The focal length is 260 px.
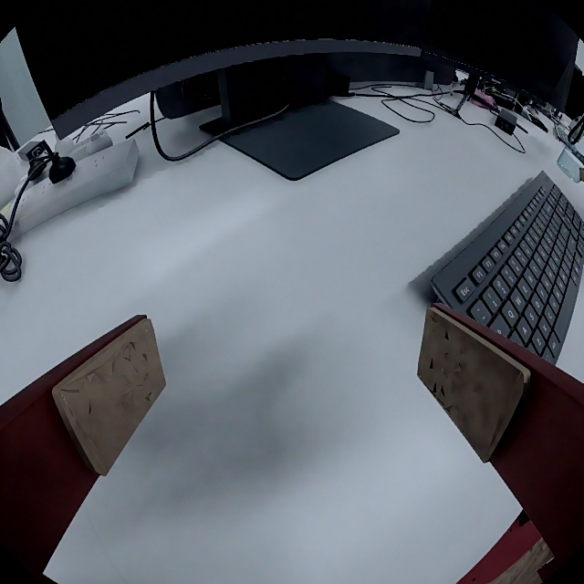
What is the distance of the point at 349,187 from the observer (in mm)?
242

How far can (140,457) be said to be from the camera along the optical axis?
0.123m

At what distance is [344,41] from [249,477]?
423 millimetres

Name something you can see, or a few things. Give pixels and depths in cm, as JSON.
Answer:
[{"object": "coiled black cable", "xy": [9, 254], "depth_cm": 17.8}, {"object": "black power adapter", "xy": [511, 122], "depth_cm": 38.6}]

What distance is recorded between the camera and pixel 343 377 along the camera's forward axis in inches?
6.04

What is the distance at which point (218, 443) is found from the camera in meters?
0.132

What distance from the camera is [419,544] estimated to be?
0.095 m

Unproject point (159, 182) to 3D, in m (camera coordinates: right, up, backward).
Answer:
(-0.147, 0.122, -0.251)

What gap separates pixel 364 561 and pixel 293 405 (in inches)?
4.46

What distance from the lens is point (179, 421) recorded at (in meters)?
0.137

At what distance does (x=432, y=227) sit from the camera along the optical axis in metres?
0.219

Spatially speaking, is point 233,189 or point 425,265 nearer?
point 425,265

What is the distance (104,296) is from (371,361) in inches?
8.22

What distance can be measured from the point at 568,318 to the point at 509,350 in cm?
27.0

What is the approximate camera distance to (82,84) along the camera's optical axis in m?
0.099

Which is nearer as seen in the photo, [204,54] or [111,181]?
[204,54]

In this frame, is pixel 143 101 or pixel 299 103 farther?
pixel 143 101

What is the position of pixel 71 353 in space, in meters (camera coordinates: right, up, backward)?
(-0.173, -0.048, -0.153)
